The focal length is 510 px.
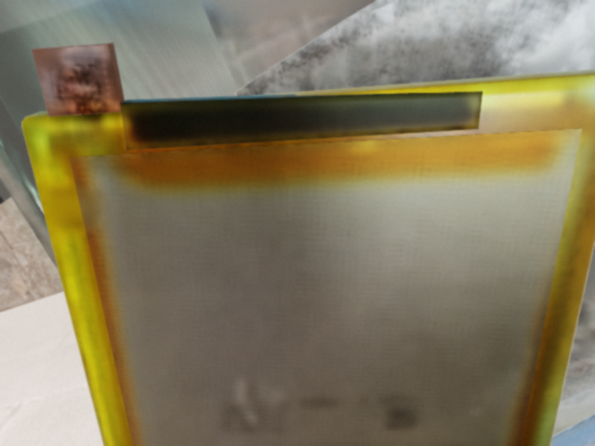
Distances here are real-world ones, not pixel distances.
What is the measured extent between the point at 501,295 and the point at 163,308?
0.042m

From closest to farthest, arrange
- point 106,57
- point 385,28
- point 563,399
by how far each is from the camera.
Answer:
point 106,57 → point 385,28 → point 563,399

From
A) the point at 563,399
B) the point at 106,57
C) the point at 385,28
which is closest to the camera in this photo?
the point at 106,57

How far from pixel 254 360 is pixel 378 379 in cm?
1.7

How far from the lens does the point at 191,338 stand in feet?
0.216

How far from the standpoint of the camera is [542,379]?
0.220 ft

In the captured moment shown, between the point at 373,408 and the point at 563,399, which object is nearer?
the point at 373,408

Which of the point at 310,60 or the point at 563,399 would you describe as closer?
the point at 310,60

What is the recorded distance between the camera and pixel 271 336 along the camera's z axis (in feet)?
0.215

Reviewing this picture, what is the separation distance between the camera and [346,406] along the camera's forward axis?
70mm

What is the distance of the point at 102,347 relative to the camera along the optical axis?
6.7 cm

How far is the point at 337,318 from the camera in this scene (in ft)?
0.210

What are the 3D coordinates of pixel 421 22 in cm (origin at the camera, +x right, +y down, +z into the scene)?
(1.8, -2.9, 7.4)

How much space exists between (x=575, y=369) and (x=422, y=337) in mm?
59

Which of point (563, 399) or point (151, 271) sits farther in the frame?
point (563, 399)

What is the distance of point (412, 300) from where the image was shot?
63mm

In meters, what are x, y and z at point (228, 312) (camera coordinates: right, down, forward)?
(-0.009, 0.011, 0.064)

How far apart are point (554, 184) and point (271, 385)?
0.043 metres

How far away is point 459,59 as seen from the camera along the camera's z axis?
0.250 feet

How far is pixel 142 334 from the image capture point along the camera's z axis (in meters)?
0.066

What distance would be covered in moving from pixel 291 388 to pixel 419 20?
0.181 ft

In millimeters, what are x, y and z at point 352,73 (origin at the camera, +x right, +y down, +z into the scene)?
(9, -23, 79)
